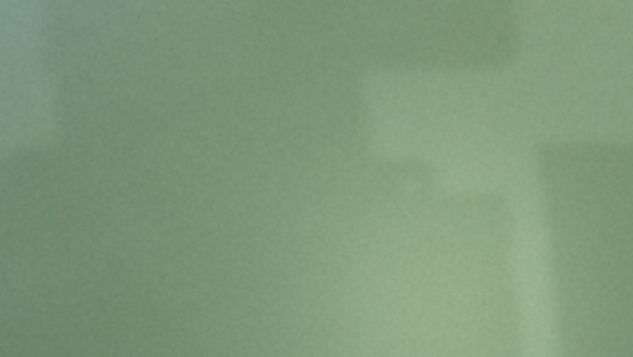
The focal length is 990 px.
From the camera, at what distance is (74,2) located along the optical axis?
23.6cm

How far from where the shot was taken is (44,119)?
22.5 centimetres

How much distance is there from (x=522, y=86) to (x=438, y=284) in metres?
0.049

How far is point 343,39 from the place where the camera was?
224 millimetres

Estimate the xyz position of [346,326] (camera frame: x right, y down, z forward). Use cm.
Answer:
(0.6, 3.0, 20.0)

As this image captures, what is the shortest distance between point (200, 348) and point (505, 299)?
6.2cm

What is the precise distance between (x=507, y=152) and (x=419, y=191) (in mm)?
21

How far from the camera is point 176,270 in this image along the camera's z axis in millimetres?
208

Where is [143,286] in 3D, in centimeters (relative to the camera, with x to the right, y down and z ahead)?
(-3.5, 2.2, 20.8)

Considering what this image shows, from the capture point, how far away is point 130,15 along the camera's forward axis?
0.763 ft

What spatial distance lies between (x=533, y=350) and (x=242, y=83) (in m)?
0.086

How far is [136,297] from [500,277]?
0.075 m

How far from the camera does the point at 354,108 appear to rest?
21.7 cm

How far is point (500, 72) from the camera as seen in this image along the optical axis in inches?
8.50

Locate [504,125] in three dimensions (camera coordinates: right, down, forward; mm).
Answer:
(41, -11, 211)

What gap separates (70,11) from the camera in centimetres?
23.5

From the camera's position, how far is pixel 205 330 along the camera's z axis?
0.666 ft
